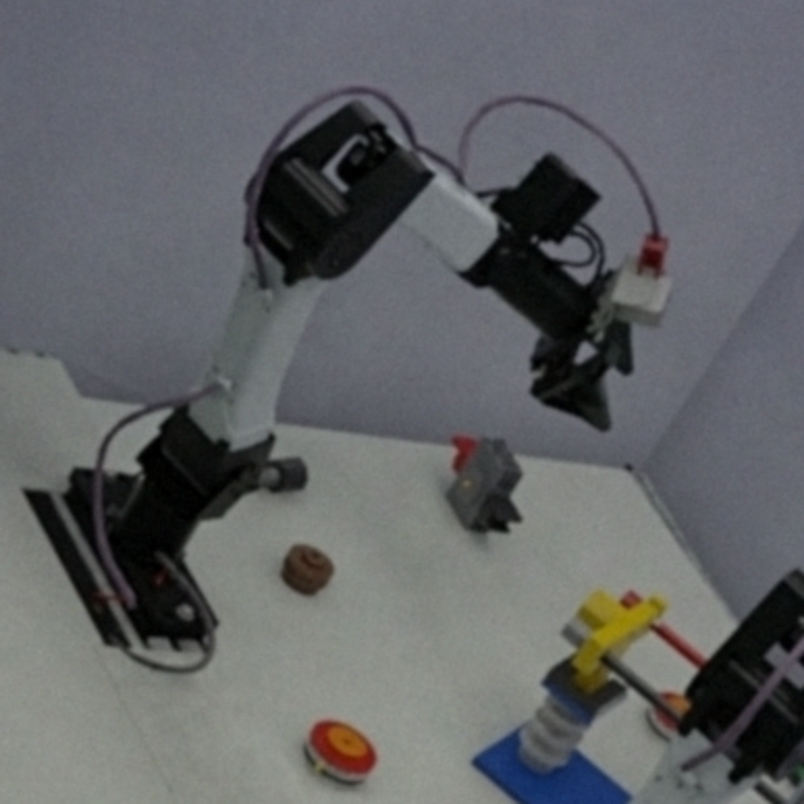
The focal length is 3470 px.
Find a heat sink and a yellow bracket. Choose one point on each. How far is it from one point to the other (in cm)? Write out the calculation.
Heat sink: at (487, 472), depth: about 329.0 cm
Yellow bracket: at (605, 615), depth: about 295.5 cm
Offset across the image: about 16.5 cm
Depth offset = 329.0 - 295.5 = 33.5 cm
Straight-line distance = sqrt(offset across the image^2 + depth offset^2) = sqrt(16.5^2 + 33.5^2) = 37.3 cm
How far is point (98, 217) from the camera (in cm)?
308.9
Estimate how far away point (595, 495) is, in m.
3.491
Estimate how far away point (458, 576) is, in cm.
324.2
